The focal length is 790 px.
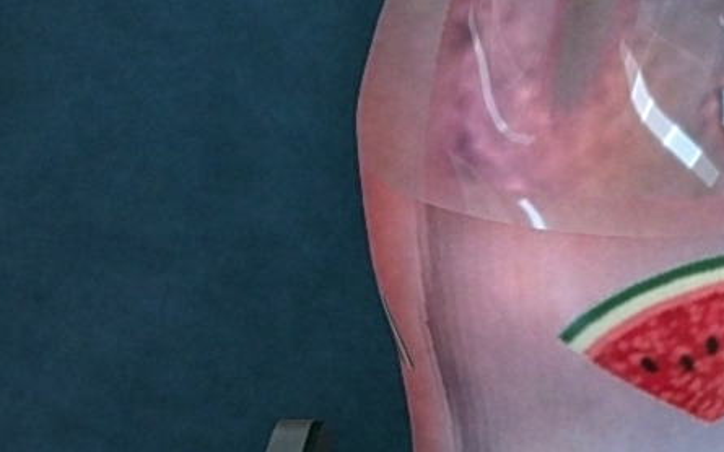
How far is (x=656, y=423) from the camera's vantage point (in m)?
0.089

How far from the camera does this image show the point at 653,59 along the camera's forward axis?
7.4 cm

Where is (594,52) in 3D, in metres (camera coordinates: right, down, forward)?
(0.024, -0.018, 0.077)

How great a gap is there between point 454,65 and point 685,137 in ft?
0.084

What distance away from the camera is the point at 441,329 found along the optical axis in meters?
0.097

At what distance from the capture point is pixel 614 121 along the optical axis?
0.076 metres

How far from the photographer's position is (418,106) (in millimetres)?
88

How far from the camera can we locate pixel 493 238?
0.085 metres

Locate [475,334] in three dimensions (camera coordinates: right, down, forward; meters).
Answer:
(0.014, 0.013, 0.093)

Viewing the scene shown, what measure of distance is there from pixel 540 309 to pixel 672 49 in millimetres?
31

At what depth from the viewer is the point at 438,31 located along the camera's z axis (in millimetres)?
85

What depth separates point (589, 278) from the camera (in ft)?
0.268

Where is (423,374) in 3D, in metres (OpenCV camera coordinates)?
(0.009, 0.019, 0.107)

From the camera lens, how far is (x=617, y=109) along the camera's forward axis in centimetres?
7.5
